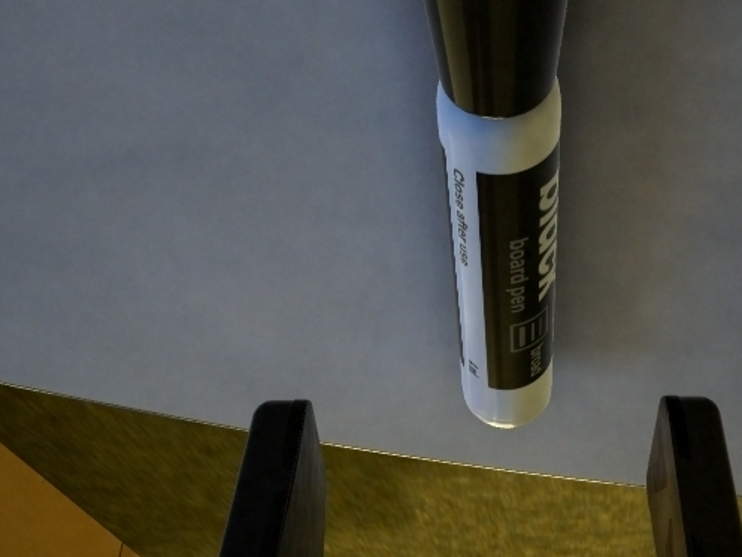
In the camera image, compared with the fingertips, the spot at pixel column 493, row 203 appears higher.
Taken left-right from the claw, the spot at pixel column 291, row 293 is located 4 cm left.
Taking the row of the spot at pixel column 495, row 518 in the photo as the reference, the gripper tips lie above it.
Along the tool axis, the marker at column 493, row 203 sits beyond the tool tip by 3 cm.
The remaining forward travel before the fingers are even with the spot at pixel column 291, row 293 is 6 cm.
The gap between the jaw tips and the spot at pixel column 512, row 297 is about 4 cm.
